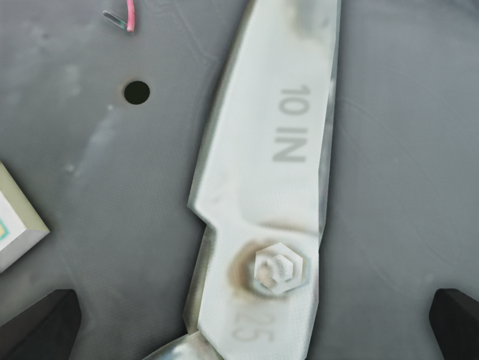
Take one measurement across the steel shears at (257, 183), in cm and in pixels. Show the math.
Physical size ≈ 3.8 cm
Edges: (195, 169), (327, 199)
Size in pixels = √((327 - 195)² + (199 - 169)²) = 135 px
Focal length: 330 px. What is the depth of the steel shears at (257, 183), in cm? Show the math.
Depth = focal length × physical size / size in pixels = 330 × 3.8 / 135 = 9.3 cm
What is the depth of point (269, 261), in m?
0.082
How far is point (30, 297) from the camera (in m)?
0.100
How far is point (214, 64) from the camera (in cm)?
11.6
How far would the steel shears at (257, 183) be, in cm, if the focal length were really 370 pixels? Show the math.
Depth = focal length × physical size / size in pixels = 370 × 3.8 / 135 = 10.4 cm
